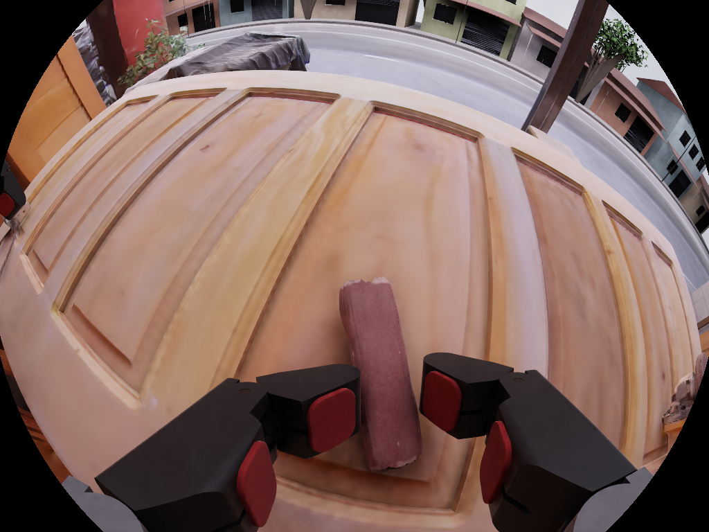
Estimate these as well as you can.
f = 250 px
The red sanding block @ (x=377, y=367) lies at roughly 14.8 centimeters from the camera.
The estimated depth of pixel (x=255, y=278) from the camera is 19.8 centimeters.
Comparing pixel (x=218, y=199) with pixel (x=185, y=396), the object at greater depth is pixel (x=218, y=199).
